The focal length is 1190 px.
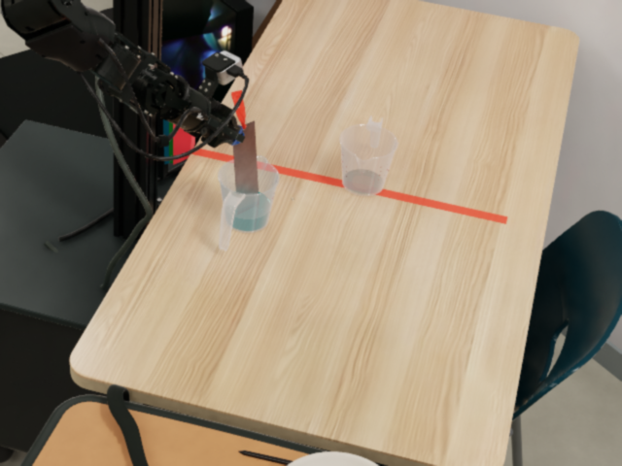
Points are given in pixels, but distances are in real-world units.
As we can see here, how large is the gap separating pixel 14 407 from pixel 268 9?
1.547 metres

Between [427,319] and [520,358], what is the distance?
14.5 centimetres

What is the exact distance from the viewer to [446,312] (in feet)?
5.740

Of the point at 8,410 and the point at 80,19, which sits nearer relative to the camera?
the point at 80,19

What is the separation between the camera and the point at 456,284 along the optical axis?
70.76 inches

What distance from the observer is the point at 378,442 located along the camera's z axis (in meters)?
1.550

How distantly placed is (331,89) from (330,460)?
0.887 metres

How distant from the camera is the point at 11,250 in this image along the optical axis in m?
2.097

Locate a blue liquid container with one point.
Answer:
[238,207]

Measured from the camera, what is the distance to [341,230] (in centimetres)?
187.7

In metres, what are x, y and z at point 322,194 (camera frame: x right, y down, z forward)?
(0.018, -0.063, 1.944)

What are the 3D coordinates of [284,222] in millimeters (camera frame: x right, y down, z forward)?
(-42, -16, 1881)

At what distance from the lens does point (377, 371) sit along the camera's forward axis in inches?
64.86

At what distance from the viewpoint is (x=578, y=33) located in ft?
8.068

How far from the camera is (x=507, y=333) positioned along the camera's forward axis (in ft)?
5.657

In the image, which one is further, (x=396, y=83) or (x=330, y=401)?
(x=396, y=83)

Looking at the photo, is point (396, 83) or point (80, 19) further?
point (396, 83)

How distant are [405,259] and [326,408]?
336 millimetres
